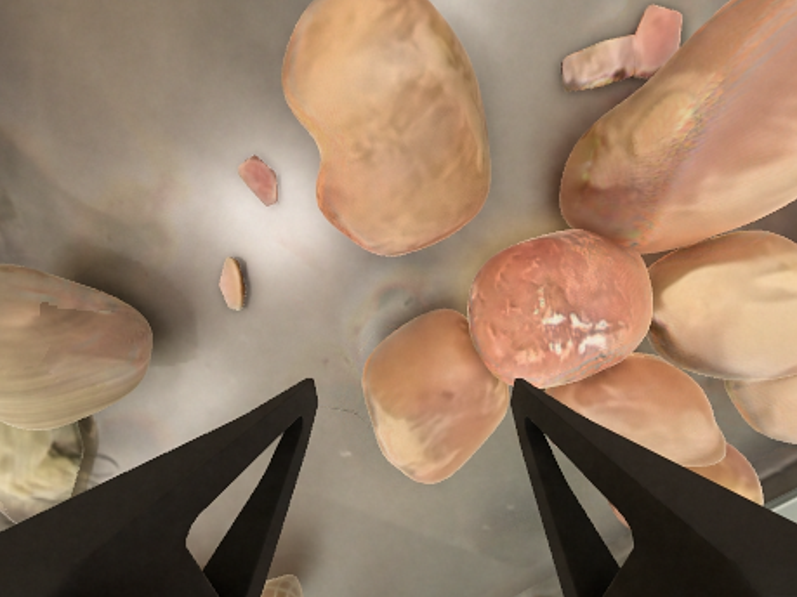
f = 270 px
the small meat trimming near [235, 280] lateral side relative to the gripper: left
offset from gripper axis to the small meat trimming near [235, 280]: left 17.6 centimetres / down 1.2 centimetres
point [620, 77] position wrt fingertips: right 15.3 centimetres / up 14.7 centimetres / forward 16.9 centimetres
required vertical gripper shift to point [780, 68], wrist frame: up 12.7 centimetres
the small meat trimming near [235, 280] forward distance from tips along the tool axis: 16.2 centimetres
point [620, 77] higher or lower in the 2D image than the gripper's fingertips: higher
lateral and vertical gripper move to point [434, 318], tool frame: right 1.7 centimetres / down 3.6 centimetres
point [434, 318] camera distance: 24.6 centimetres
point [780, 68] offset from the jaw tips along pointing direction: 7.7 centimetres
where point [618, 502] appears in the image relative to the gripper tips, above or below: below
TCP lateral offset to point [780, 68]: right 17.4 centimetres
